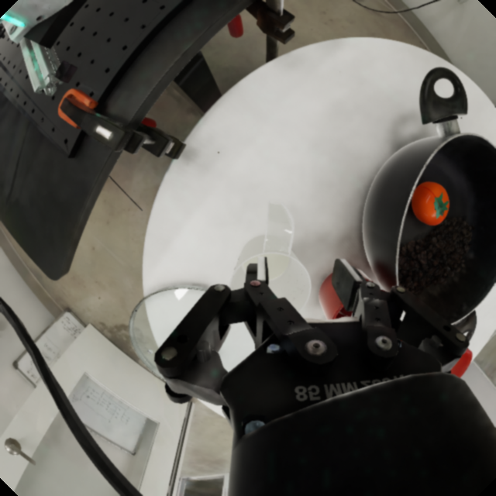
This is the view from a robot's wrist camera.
With respect to the fingers, the point at (235, 98) is located on the left.
I need to move sideways to line up with the point at (487, 177), and the move is 305 mm right.
The photo places the point at (235, 98) at a depth of 240 mm.
The forward distance from the fingertips along the tool axis to the point at (487, 177) is 81 mm.
From the hand camera's perspective, the point at (235, 98) is offset from the gripper centerline by 154 mm up.
Lining up the fingers on the point at (477, 195) means moving them 325 mm right and 66 mm up.
Measured along the approach axis, the fingertips are short of the point at (477, 195) by 111 mm.
In the wrist camera frame, the gripper points at the point at (487, 177) by going up.
